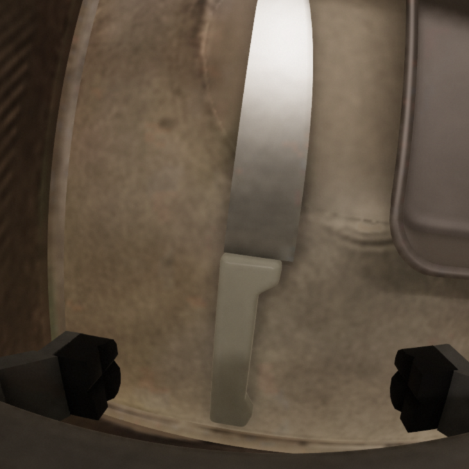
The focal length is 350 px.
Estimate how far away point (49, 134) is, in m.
0.206
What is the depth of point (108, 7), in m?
0.213
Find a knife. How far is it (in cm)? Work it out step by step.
Location: (253, 198)
Edge pixels: (232, 172), (304, 182)
Size in pixels = sqrt((304 - 232)^2 + (182 - 172)^2) = 73 px
True size: about 4.2 cm
Distance = focal length * true size / size in pixels = 350 * 4.2 / 73 = 20.1 cm
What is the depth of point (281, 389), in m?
0.223
